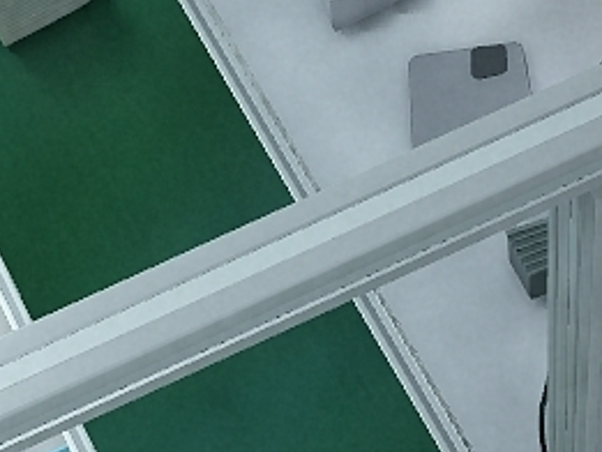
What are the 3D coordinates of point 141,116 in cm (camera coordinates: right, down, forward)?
(-14.7, -10.1, 193.1)

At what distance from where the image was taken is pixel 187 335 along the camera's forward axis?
94.0 centimetres

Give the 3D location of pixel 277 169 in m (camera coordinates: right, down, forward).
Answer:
(-0.021, -0.051, 1.887)

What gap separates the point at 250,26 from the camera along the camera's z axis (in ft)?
7.530

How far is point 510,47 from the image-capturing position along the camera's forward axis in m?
2.234

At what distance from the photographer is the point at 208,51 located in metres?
1.958

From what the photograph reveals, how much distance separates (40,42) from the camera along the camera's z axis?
1984mm

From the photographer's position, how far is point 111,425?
178.2cm

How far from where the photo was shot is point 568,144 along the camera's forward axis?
0.963m

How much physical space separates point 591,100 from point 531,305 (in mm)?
1131

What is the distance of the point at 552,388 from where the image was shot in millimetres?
1282

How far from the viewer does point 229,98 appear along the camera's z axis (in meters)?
1.929

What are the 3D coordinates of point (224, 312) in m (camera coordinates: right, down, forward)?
(-0.034, 0.039, 0.941)
